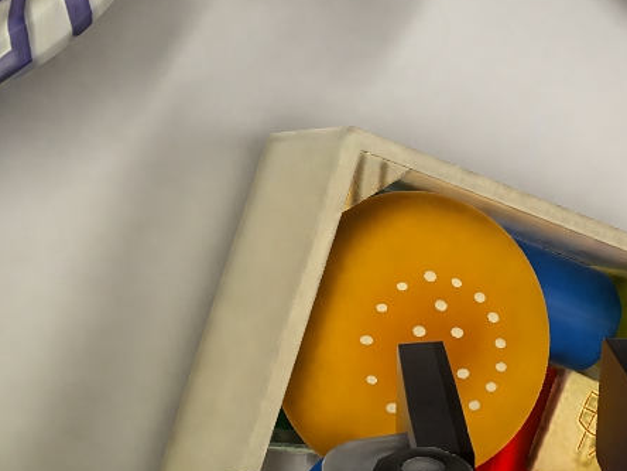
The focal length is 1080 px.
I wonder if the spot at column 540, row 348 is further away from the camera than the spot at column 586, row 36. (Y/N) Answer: N.
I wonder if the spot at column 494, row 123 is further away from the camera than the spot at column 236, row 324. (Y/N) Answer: Y.
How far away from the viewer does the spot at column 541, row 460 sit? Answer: 28.3 centimetres.
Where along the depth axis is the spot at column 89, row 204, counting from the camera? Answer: 27.5 centimetres.
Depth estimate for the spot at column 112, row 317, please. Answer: 27.8 centimetres.
